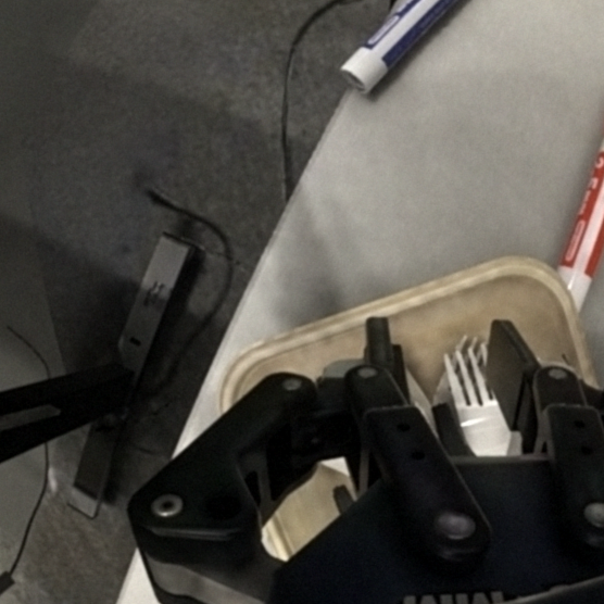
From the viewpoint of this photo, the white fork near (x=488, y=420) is 23 centimeters away.
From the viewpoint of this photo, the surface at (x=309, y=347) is 20 centimeters away.
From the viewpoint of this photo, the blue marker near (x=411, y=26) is 23 centimeters away.
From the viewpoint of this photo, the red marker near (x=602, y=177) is 22 centimeters away.
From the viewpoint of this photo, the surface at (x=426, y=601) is 7 centimeters away.
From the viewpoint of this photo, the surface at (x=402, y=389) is 23 centimeters away.
